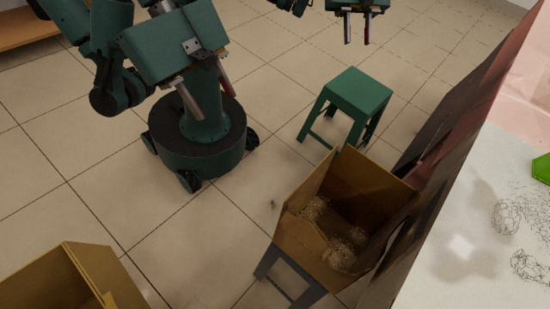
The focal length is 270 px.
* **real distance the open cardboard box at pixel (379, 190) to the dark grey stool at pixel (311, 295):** 414 mm
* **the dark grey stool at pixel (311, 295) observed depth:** 865 mm
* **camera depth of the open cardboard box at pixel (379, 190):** 738 mm
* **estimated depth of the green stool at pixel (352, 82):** 1386 mm
